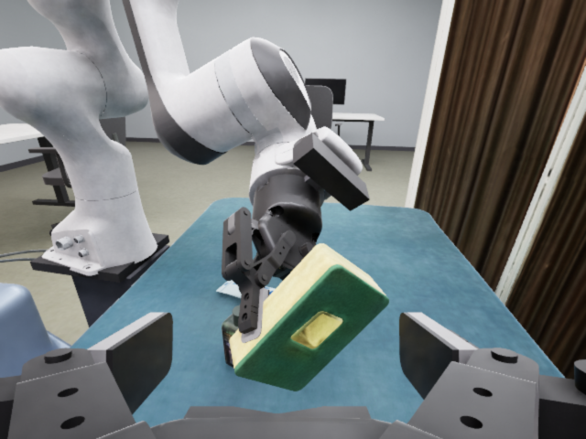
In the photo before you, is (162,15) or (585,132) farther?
(585,132)

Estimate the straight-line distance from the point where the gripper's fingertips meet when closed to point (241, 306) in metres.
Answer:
0.116

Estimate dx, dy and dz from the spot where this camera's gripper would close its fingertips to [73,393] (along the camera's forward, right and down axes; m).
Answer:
(-0.072, -0.031, -0.018)

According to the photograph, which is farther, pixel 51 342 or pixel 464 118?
pixel 464 118

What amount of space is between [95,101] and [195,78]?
0.286 meters

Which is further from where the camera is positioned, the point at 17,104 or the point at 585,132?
the point at 585,132

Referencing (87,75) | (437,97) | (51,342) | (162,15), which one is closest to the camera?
(162,15)

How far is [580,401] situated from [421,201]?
53.44 inches

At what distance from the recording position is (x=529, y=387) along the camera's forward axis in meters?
0.045

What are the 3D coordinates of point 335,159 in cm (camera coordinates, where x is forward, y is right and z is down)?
(29.0, 4.2, -5.9)

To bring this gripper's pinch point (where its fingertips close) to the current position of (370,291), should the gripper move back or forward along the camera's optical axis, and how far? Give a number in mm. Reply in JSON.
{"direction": "forward", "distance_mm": 94}

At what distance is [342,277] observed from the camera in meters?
0.195

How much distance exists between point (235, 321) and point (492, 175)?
1056 mm

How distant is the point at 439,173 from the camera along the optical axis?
3.975ft

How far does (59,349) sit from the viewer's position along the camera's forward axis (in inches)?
2.68

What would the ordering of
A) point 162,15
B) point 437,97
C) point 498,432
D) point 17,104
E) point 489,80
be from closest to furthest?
point 498,432
point 162,15
point 17,104
point 489,80
point 437,97

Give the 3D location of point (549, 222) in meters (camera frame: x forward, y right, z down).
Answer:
(0.904, 0.783, 0.010)

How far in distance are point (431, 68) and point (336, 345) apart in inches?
48.76

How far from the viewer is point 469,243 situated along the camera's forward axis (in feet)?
3.790

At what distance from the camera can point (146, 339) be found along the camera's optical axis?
0.091 meters

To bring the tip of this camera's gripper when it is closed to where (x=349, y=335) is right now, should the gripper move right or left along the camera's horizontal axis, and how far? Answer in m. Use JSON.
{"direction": "right", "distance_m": 0.046}

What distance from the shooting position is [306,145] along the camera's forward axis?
272 mm

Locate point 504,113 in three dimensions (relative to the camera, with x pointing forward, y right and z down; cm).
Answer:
(97.0, 69.0, -34.6)

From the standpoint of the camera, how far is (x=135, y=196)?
60.1 centimetres

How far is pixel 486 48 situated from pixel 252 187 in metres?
1.084

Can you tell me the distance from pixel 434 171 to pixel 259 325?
1.219m

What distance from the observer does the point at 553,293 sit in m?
0.892
